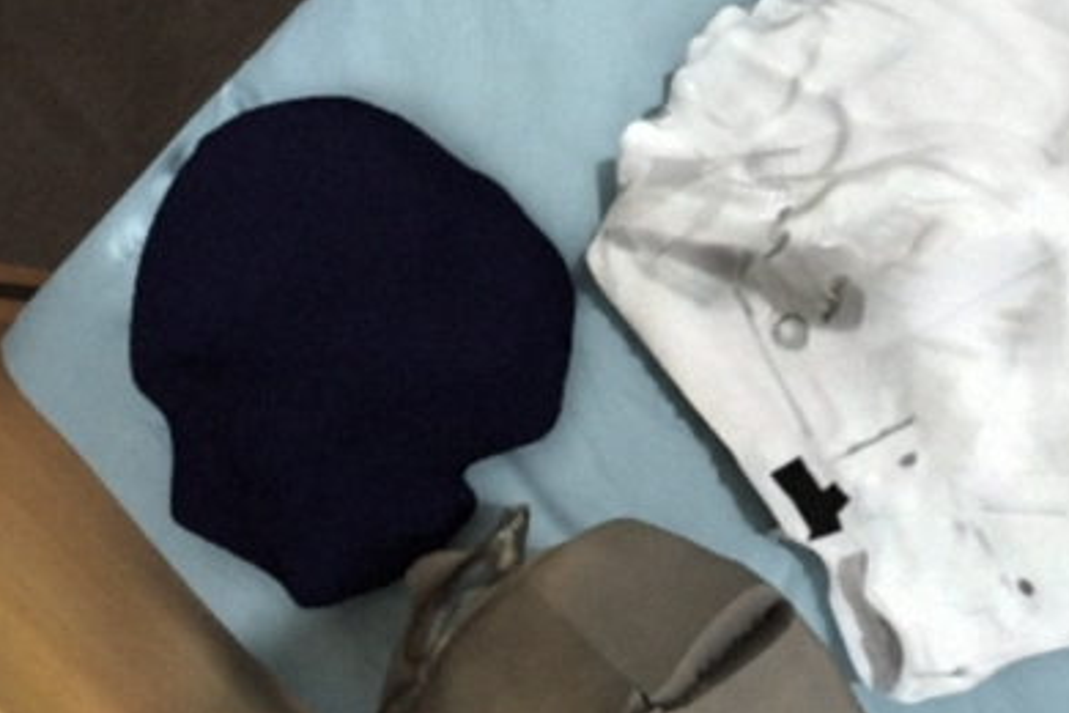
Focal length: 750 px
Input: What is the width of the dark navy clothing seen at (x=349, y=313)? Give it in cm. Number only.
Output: 22.8
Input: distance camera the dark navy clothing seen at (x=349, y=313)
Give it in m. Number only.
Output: 0.383
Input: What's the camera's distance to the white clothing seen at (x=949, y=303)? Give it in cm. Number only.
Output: 35.6
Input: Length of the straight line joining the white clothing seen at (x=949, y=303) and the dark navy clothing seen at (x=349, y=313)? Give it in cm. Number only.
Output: 29.3
